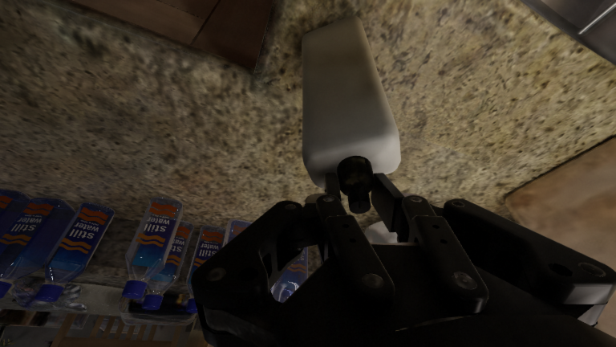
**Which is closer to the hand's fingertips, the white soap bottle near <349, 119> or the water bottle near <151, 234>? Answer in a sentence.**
Comparing the white soap bottle near <349, 119> with the water bottle near <151, 234>, the fingertips are nearer to the white soap bottle.

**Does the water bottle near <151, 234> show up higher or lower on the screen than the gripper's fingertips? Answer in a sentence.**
The water bottle near <151, 234> is lower in the image.

